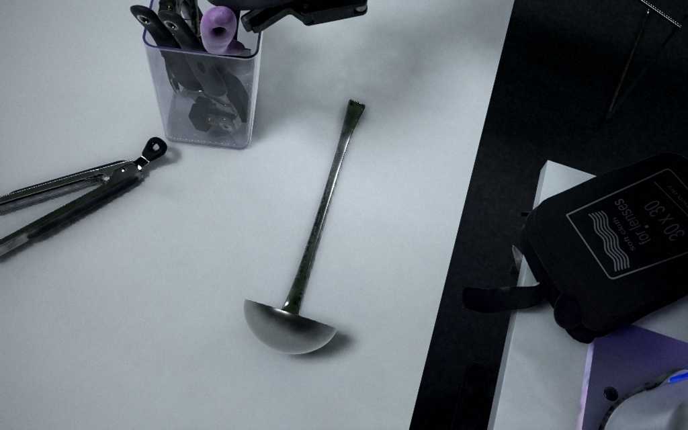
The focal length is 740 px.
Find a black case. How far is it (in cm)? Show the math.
Pixel: (633, 267)
Endpoints: (556, 194), (619, 327)
Apparent span = √((619 - 556)² + (327 - 194)²) = 147 px
Actual span ≈ 14.0 cm
Depth = focal length × actual span / apparent span = 740 × 14.0 / 147 = 70.5 cm
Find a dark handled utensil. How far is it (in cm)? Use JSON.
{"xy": [158, 26], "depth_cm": 64.3}
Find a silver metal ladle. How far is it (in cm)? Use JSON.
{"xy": [265, 324], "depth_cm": 64.6}
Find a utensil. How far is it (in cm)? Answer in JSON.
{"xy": [222, 33], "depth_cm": 55.5}
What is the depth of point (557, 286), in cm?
72.6
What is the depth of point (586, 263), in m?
0.698
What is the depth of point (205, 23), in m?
0.538
